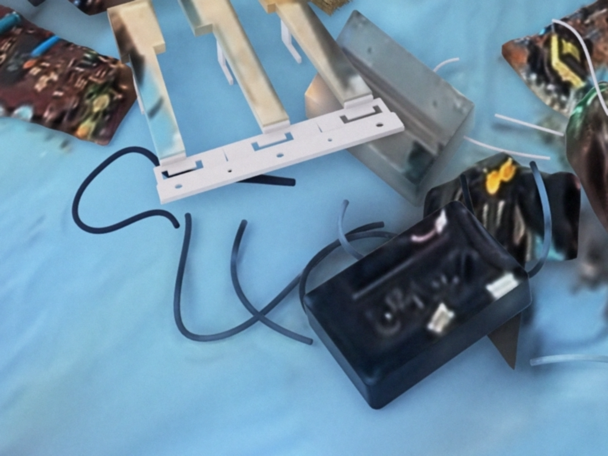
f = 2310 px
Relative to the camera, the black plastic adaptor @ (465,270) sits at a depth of 133 centimetres.
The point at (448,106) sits 145 centimetres from the camera.
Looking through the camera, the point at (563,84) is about 148 centimetres away.
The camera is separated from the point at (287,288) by 137 centimetres.
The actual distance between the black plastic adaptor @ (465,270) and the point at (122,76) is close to 30 centimetres.
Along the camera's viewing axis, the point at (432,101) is 145 centimetres out.
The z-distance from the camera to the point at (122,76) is 150 centimetres.
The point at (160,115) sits 144 centimetres from the camera.
